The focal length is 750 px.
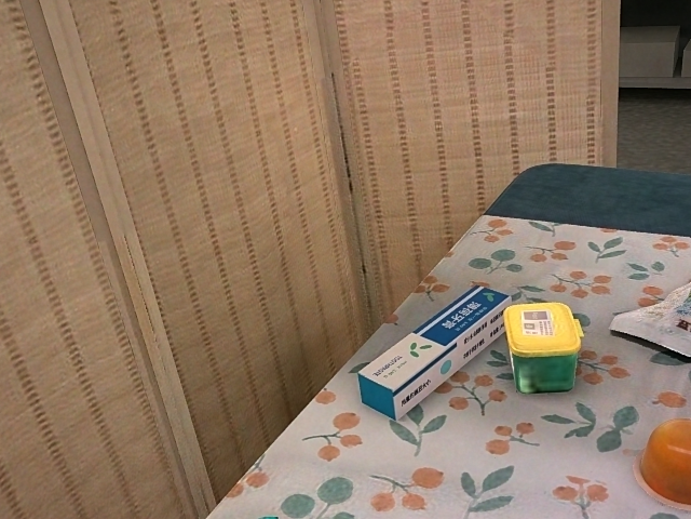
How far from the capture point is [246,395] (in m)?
1.367

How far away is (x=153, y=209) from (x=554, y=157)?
74.0 cm

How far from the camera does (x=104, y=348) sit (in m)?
1.105

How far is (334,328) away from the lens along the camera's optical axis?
151.9cm

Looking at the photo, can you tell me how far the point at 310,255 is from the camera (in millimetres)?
1417

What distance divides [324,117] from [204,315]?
0.416m

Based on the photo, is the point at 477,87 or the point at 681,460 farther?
the point at 477,87

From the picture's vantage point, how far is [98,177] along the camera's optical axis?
1.037 m

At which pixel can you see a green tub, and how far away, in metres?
(545, 378), 0.789 metres

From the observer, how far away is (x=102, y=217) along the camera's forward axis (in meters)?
1.058

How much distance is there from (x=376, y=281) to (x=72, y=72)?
2.502 feet

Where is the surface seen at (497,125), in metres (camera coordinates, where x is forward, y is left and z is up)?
(1.380, -0.278, 0.244)

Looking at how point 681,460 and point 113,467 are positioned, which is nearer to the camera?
point 681,460

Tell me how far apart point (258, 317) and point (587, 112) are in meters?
0.698

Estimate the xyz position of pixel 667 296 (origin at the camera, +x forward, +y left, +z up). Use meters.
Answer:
(0.914, -0.391, -0.045)

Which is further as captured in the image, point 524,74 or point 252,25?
point 524,74

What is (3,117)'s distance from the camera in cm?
92.0

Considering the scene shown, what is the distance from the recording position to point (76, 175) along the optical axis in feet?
3.325
